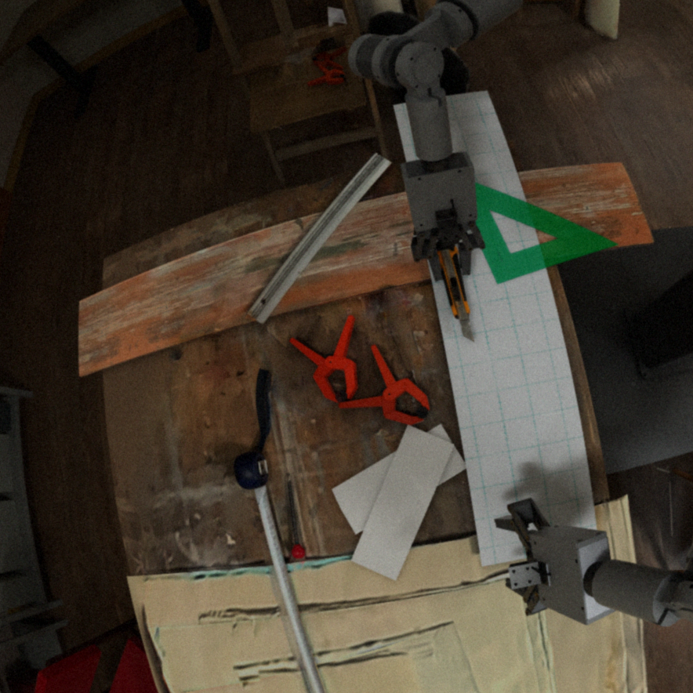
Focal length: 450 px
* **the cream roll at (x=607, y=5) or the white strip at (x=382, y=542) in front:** The white strip
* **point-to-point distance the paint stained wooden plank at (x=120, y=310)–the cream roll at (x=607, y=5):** 2324 mm
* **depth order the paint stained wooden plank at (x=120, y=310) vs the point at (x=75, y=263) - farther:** The point at (x=75, y=263)
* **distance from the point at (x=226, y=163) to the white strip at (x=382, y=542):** 1708 mm
